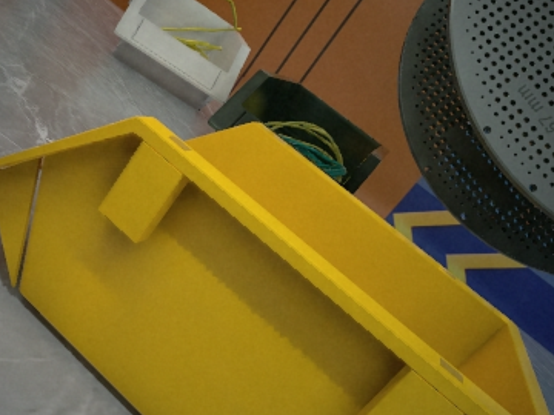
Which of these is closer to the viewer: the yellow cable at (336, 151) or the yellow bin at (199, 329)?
yellow bin
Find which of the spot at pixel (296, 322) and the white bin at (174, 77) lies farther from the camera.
white bin at (174, 77)
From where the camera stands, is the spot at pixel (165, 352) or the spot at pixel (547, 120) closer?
spot at pixel (165, 352)
